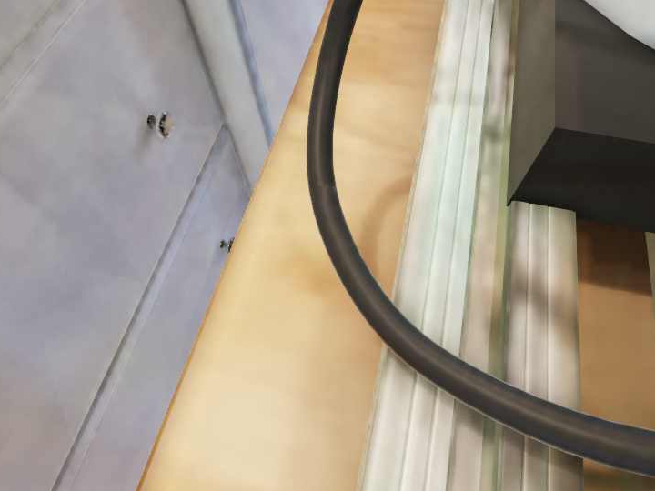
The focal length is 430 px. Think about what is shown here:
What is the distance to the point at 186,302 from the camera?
2.216 ft

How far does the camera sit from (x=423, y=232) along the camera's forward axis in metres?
0.098

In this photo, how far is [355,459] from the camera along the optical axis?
0.111m

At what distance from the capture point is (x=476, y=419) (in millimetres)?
91

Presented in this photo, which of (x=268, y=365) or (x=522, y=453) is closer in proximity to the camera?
(x=522, y=453)

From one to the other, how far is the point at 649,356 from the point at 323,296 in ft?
0.302

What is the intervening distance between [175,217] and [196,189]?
7.0cm

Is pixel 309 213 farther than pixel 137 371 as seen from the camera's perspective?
No

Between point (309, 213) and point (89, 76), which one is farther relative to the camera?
point (89, 76)

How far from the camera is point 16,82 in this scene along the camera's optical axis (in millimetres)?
320

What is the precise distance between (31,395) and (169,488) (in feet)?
1.242

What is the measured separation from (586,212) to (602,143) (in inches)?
0.93

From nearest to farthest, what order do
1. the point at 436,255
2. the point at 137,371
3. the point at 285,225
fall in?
1. the point at 436,255
2. the point at 285,225
3. the point at 137,371

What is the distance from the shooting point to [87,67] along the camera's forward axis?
38.2 cm

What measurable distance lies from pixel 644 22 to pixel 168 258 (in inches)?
23.17

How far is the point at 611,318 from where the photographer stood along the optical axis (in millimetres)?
124

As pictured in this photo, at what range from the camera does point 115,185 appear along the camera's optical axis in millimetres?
453

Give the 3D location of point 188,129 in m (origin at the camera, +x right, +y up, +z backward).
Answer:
(-0.184, 0.154, -0.575)

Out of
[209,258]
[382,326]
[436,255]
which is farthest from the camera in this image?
[209,258]

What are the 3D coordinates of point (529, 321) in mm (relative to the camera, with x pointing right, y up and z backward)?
(41, -15, -88)

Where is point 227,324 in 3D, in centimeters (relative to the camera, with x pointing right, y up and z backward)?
(-2.9, -2.3, -12.8)

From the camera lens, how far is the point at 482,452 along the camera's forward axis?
0.088 metres
